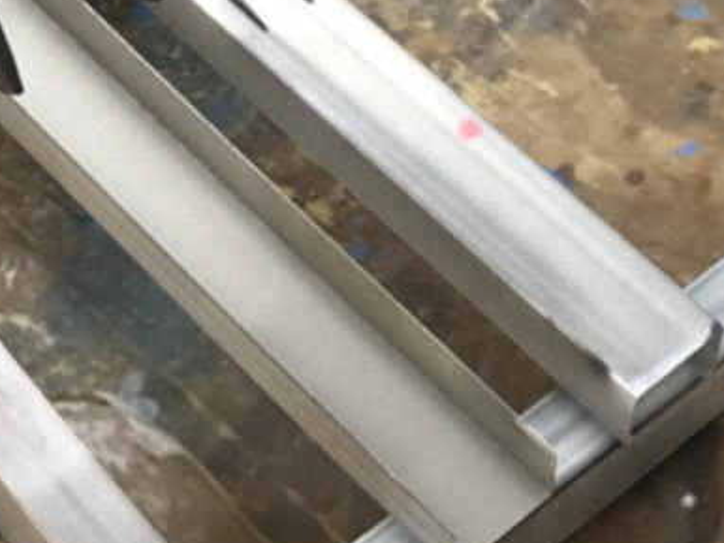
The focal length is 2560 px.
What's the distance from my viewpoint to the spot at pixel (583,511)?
104.6 centimeters
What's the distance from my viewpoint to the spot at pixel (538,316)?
101.1 centimeters
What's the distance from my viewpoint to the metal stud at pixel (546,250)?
102.5 centimeters
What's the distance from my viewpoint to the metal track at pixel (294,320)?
104.6 centimeters
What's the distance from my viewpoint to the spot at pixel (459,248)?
103.1 centimeters
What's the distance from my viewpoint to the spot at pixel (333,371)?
103.3 centimeters
